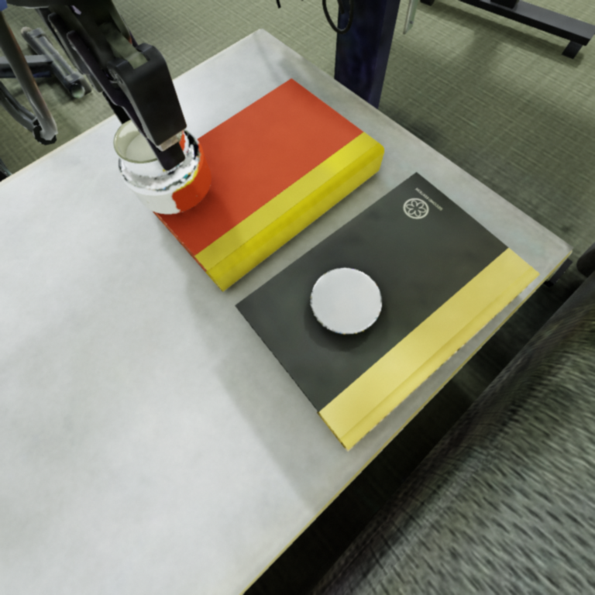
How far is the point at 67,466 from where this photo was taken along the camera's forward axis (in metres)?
0.311

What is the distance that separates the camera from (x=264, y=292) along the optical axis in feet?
1.043

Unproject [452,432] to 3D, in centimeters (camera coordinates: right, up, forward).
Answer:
(21.0, -18.3, 45.2)

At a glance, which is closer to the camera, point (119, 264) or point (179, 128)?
point (179, 128)

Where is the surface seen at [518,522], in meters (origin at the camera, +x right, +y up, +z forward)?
(0.206, -0.209, 0.311)

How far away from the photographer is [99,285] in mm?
379

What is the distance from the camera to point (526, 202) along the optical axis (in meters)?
0.915

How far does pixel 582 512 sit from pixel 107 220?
58.1cm

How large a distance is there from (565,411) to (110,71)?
0.480 m

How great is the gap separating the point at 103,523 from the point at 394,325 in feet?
1.014

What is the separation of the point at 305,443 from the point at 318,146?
31.8cm

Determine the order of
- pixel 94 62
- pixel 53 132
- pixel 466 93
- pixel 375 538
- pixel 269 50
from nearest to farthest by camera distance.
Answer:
pixel 53 132 < pixel 94 62 < pixel 375 538 < pixel 269 50 < pixel 466 93

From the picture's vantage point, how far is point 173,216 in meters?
0.358

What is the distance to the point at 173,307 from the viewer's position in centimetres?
36.5

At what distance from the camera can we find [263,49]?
517mm

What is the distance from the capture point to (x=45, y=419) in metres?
0.327

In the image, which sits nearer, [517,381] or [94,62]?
[94,62]
